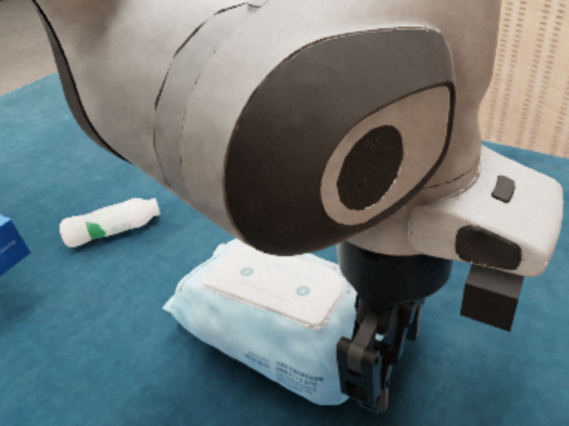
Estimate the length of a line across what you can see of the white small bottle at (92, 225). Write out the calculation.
Actual size ≈ 10.9 cm
Opposite edges: (61, 235), (150, 208)
Apparent size = √((150 - 61)² + (235 - 208)²) = 93 px
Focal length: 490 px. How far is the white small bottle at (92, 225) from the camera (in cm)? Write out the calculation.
Distance = focal length · actual size / apparent size = 490 · 10.9 / 93 = 57.4 cm
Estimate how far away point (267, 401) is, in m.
0.410
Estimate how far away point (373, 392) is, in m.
0.310
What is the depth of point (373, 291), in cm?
30.1
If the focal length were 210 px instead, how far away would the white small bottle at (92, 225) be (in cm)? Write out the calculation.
Distance = focal length · actual size / apparent size = 210 · 10.9 / 93 = 24.6 cm
